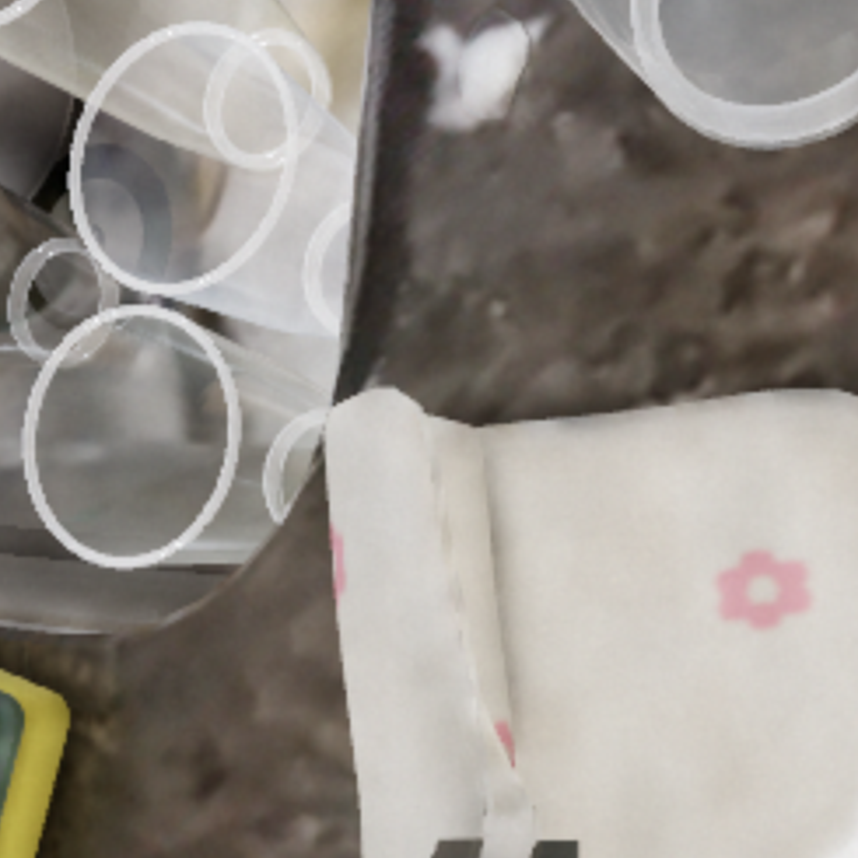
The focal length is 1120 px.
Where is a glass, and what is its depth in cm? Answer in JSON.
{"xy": [166, 201], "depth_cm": 38.5}
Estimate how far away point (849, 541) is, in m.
0.223
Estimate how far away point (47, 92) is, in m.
0.476
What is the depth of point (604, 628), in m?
0.240
